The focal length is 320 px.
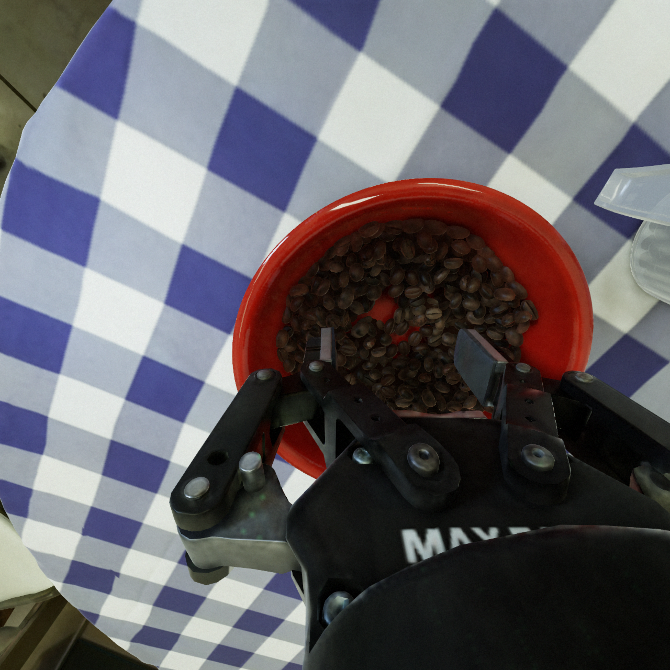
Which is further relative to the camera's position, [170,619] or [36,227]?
[170,619]

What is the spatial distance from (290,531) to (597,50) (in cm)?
22.4

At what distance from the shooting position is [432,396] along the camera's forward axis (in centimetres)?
18.7

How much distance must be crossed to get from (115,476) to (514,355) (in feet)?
0.978

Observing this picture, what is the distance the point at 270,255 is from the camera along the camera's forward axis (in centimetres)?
12.7

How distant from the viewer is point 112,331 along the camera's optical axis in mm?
200

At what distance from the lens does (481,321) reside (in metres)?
0.180

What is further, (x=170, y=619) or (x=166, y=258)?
(x=170, y=619)

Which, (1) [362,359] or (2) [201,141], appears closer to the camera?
(2) [201,141]

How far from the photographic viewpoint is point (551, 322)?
0.498 feet

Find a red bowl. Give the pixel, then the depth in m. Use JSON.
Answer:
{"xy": [541, 249], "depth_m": 0.128}

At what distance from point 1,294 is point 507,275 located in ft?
0.930

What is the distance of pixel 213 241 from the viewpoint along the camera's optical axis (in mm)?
178

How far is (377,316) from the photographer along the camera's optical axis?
0.624 feet

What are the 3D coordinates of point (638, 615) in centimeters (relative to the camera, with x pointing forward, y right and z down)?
(3.0, 2.8, 2.6)

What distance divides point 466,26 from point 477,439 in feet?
0.566

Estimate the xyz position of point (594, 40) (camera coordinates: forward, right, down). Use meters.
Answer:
(0.142, 0.115, -0.130)

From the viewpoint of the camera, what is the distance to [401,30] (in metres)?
0.141
